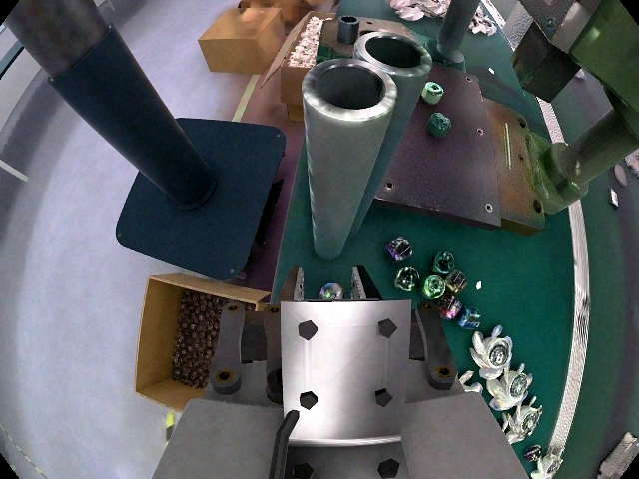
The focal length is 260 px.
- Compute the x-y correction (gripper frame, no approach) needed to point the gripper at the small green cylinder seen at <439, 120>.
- 97 mm right; 120 mm up.
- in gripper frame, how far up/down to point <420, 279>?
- 16 mm down.
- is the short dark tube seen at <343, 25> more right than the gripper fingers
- Yes.
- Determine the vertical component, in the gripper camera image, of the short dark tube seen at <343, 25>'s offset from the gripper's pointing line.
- 241 mm up.
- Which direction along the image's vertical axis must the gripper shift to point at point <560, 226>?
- Up.
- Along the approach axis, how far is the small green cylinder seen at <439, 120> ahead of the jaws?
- Approx. 56 mm.
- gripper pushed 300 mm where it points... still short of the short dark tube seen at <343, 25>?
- No.
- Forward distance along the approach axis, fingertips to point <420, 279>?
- Approx. 32 mm.
